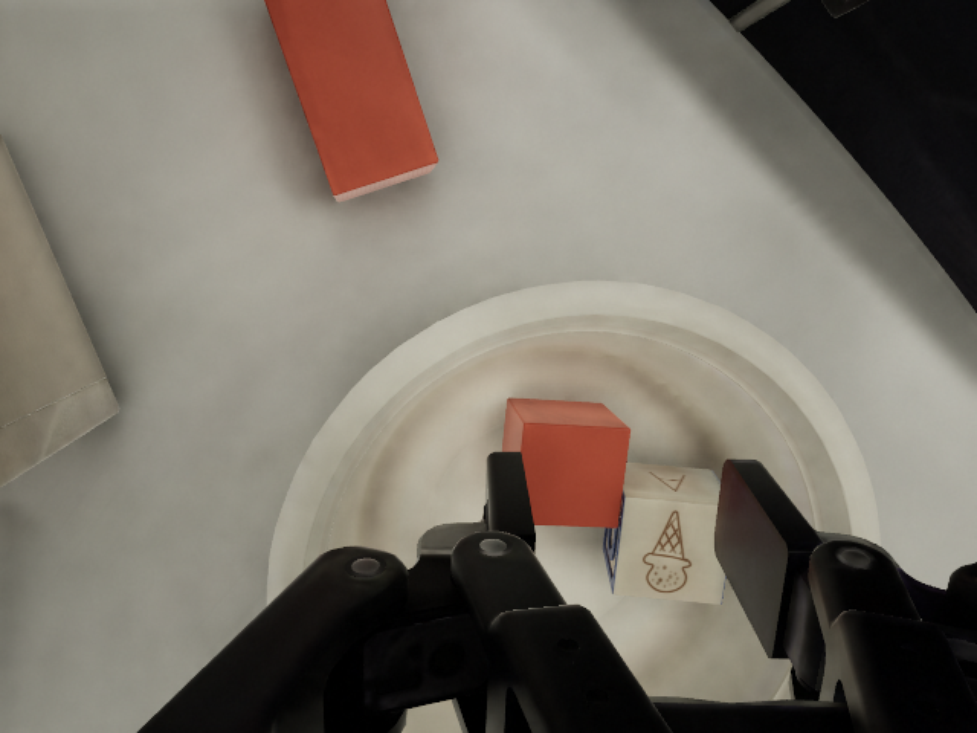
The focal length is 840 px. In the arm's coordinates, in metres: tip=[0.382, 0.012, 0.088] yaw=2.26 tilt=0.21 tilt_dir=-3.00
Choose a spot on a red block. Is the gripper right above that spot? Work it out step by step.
Red block: at (562, 489)
Where the gripper would land: (558, 435)
Gap right in the picture ≈ 0.002 m
Gap up in the picture ≈ -0.016 m
Picture right, in the arm's axes = (cos(yaw), sin(yaw)) = (cos(2.26), sin(2.26)) = (-0.636, 0.772)
Picture up, in the arm's axes = (-sin(yaw), cos(yaw)) = (-0.772, -0.636)
Move = gap right * picture right + gap up * picture up = 0.002 * (-0.636, 0.772) + (-0.016) * (-0.772, -0.636) = (0.011, 0.012) m
Target = tip + move = (0.382, 0.012) + (0.011, 0.012) = (0.393, 0.024) m
Distance to move = sqrt(0.011^2 + 0.012^2) = 0.016 m
Lined up (within 0.02 m)? 0.016 < 0.02, so yes
